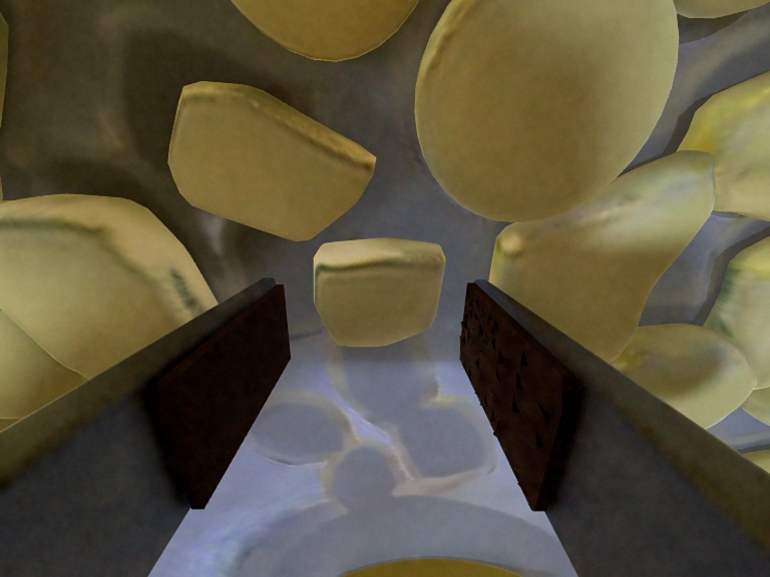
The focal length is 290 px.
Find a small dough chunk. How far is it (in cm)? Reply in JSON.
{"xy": [381, 287], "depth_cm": 7.4}
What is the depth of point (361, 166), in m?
0.07
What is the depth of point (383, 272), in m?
0.07
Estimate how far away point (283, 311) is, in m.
0.08
